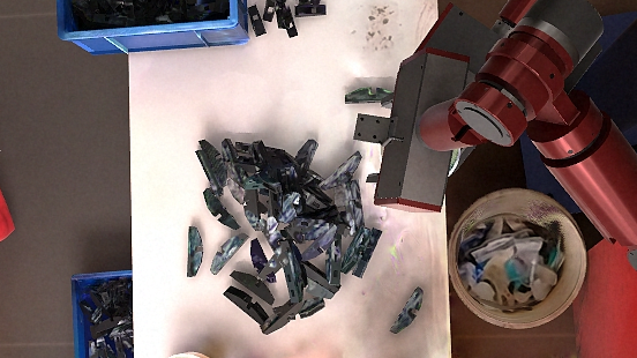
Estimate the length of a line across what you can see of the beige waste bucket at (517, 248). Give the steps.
Physical span ≈ 27.9 cm
Opposite edges: (516, 188), (516, 328)
Apparent span = 328 - 188 = 140 px
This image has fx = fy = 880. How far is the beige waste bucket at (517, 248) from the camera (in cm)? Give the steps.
Distance = focal length · physical span / apparent span = 880 · 27.9 / 140 = 175.4 cm
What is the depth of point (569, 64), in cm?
67.7
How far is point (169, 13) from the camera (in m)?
1.23
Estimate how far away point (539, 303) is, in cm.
184.8
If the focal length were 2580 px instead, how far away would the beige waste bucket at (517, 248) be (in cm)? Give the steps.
Distance = focal length · physical span / apparent span = 2580 · 27.9 / 140 = 514.2 cm
